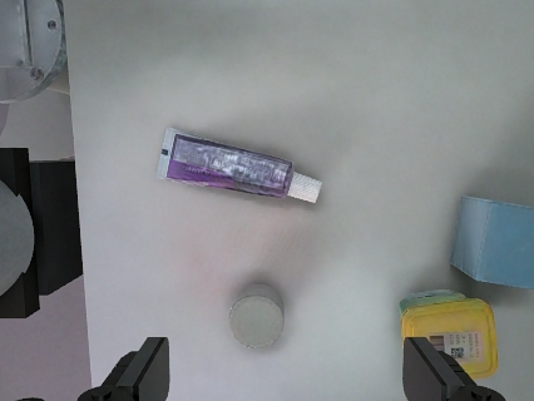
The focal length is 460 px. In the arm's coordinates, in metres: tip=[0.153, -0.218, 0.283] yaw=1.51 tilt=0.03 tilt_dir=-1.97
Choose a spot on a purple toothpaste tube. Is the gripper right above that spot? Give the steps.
Purple toothpaste tube: at (182, 149)
Spot straight below the gripper: (285, 227)
Error right in the image ≈ -0.104 m
Error up in the image ≈ 0.078 m
Image right, in the arm's axes = (cos(yaw), sin(yaw)) = (cos(1.51), sin(1.51)) = (0.061, 0.998)
Image up, in the arm's axes = (-sin(yaw), cos(yaw)) = (-0.998, 0.061)
Move = error right × image right + error up × image up = -0.104 × (0.061, 0.998) + 0.078 × (-0.998, 0.061) = (-0.084, -0.099) m
New position = tip + move = (0.153, -0.218) + (-0.084, -0.099) = (0.069, -0.317) m
Length of the move = √((-0.084)² + (-0.099)²) = 0.130 m
Lined up (within 0.02 m)? 0.130 ≥ 0.02, so no
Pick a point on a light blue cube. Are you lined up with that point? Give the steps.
Light blue cube: at (505, 244)
Spot straight below the gripper: (285, 227)
Error right in the image ≈ 0.190 m
Error up in the image ≈ -0.003 m
Image right, in the arm's axes = (cos(yaw), sin(yaw)) = (cos(1.51), sin(1.51)) = (0.061, 0.998)
Image up, in the arm's axes = (-sin(yaw), cos(yaw)) = (-0.998, 0.061)
Move = error right × image right + error up × image up = 0.190 × (0.061, 0.998) + (-0.003) × (-0.998, 0.061) = (0.015, 0.189) m
New position = tip + move = (0.153, -0.218) + (0.015, 0.189) = (0.168, -0.029) m
Length of the move = √(0.015² + 0.189²) = 0.190 m
Lined up (within 0.02 m)? 0.190 ≥ 0.02, so no
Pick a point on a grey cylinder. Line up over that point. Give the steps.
Grey cylinder: at (263, 323)
Spot straight below the gripper: (285, 227)
Error right in the image ≈ -0.021 m
Error up in the image ≈ -0.088 m
Image right, in the arm's axes = (cos(yaw), sin(yaw)) = (cos(1.51), sin(1.51)) = (0.061, 0.998)
Image up, in the arm's axes = (-sin(yaw), cos(yaw)) = (-0.998, 0.061)
Move = error right × image right + error up × image up = -0.021 × (0.061, 0.998) + (-0.088) × (-0.998, 0.061) = (0.087, -0.026) m
New position = tip + move = (0.153, -0.218) + (0.087, -0.026) = (0.240, -0.244) m
Length of the move = √(0.087² + (-0.026)²) = 0.091 m
Already lined up (within 0.02 m)? 0.091 ≥ 0.02, so no
